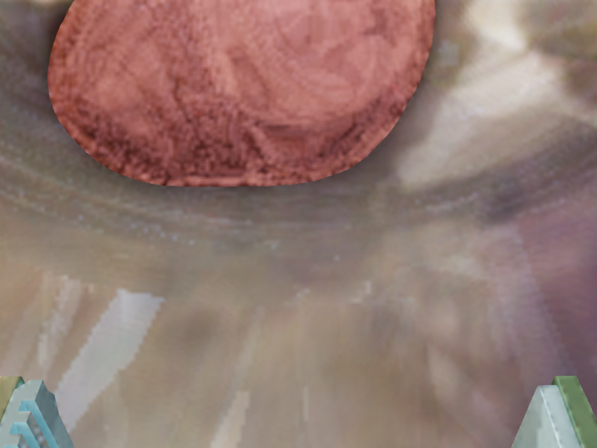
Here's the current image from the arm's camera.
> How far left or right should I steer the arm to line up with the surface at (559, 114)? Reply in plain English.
124 mm right or so.
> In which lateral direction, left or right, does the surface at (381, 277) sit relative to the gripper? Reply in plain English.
I'm going with right.
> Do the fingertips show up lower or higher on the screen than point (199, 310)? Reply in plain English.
In the picture, the fingertips appear lower than point (199, 310).
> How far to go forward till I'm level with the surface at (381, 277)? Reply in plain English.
Looks like 159 mm.
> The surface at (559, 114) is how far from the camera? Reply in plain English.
Somewhere near 292 mm.
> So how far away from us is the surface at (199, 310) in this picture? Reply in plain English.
Its depth is about 292 mm.
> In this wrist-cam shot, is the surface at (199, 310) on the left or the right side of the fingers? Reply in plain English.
From what I can see, left.
